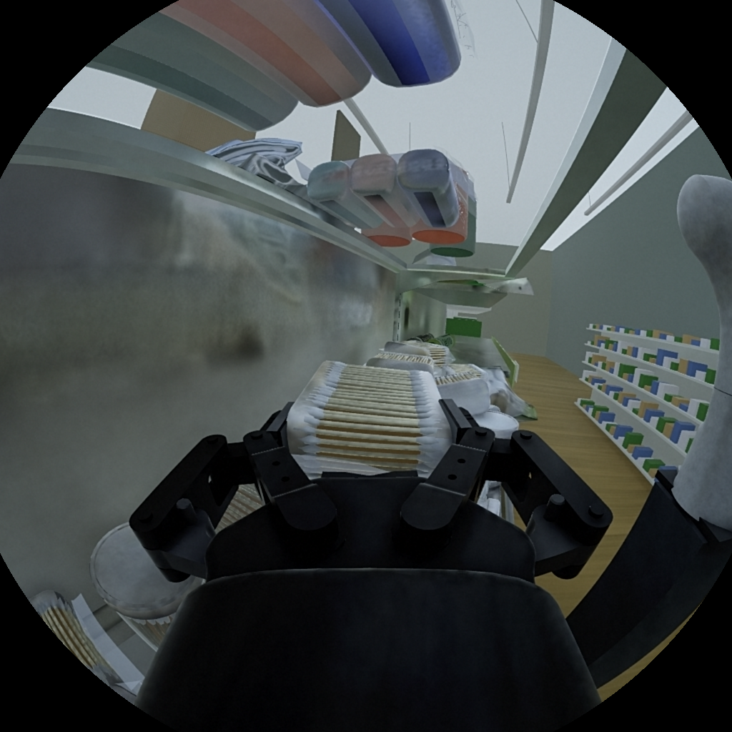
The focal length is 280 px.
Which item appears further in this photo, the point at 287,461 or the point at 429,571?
the point at 287,461

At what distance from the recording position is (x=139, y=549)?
8.1 centimetres

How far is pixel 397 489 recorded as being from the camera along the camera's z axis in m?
0.08

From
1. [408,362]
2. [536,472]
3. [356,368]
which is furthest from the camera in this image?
[408,362]

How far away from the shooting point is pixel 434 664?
14mm

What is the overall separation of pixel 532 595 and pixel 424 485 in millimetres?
43

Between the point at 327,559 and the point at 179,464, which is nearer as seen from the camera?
the point at 327,559

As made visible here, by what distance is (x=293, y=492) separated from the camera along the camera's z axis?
0.06 m

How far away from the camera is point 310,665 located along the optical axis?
0.01m

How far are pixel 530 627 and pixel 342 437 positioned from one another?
11.0cm

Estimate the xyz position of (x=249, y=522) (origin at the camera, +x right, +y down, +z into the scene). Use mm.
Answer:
(-31, 41, 62)

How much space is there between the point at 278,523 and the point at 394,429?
0.07 m

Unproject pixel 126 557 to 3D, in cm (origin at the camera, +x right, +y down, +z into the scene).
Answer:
(-10.8, 8.6, 7.4)

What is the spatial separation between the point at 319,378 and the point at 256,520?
0.348 ft

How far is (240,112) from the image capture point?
8.6 centimetres

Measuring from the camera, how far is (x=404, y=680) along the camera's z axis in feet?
0.04

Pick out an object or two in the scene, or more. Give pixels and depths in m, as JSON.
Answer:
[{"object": "red container", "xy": [454, 239], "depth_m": 0.319}, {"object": "bin bag pack", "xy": [293, 62], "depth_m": 0.059}]

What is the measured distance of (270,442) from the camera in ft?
0.34
